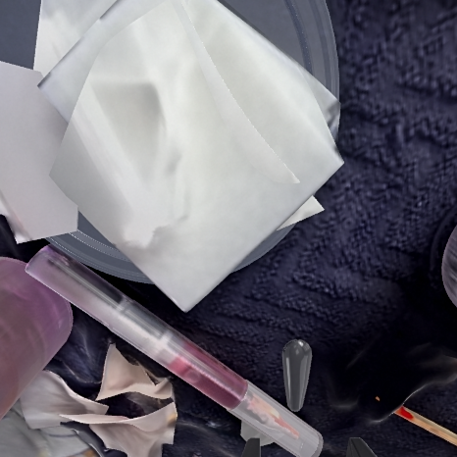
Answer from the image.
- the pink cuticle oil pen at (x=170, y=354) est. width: 12 mm
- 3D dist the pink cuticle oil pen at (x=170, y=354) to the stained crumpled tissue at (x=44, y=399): 56 mm
